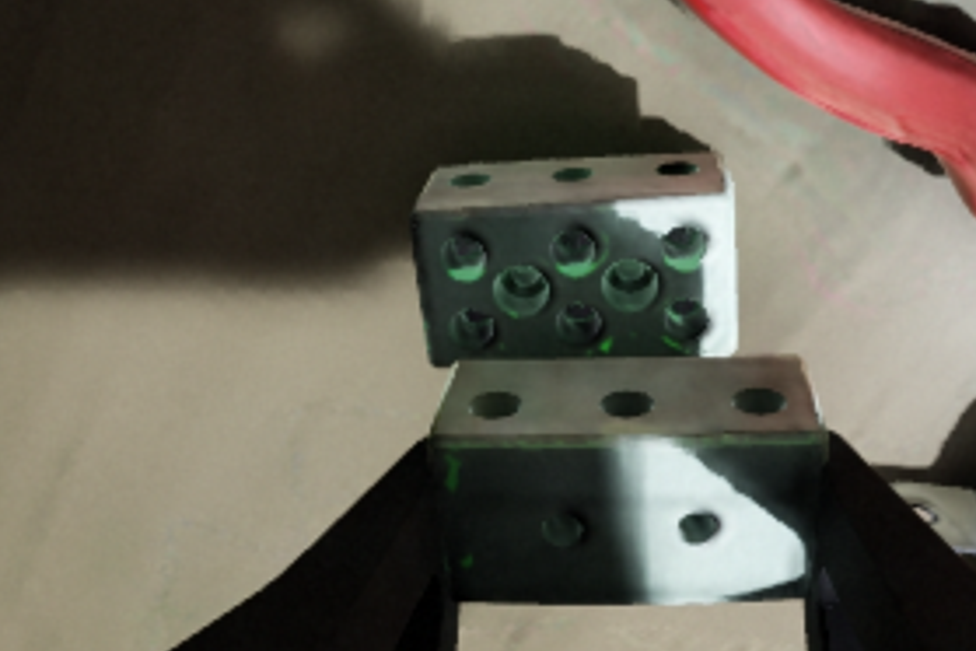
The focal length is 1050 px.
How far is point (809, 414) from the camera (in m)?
0.096
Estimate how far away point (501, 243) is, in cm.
12.0
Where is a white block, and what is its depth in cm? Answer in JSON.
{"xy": [501, 442], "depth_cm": 9.4}
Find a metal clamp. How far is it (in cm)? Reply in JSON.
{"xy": [960, 519], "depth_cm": 16.1}
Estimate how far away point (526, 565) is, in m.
0.099
